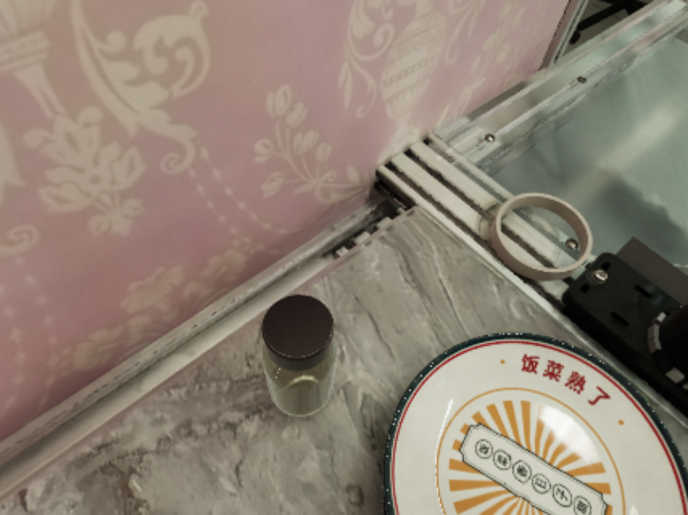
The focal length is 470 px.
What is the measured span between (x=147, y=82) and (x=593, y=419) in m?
0.362

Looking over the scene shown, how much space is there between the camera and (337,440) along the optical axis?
33.8cm

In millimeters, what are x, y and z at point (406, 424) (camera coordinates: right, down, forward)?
(43, 114, 316)

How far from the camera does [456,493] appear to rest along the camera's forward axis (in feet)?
0.999

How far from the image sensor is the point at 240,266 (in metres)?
0.432

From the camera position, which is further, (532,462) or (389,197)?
(389,197)

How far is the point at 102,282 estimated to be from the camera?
0.330 metres

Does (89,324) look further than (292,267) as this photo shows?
No

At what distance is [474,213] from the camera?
0.463 m

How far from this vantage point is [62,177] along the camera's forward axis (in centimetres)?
25.9

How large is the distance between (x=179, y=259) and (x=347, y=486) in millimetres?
208

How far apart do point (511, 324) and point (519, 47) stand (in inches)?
13.40

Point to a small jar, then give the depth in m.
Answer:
(314, 385), 0.292 m

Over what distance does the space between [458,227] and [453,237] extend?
0.014 metres

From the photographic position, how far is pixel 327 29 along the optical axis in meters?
0.318

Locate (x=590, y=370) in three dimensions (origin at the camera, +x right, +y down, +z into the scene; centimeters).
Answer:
(18.2, 8.4, 33.5)

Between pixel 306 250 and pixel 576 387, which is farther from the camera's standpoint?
pixel 306 250

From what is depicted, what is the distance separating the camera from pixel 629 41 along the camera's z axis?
2.173ft
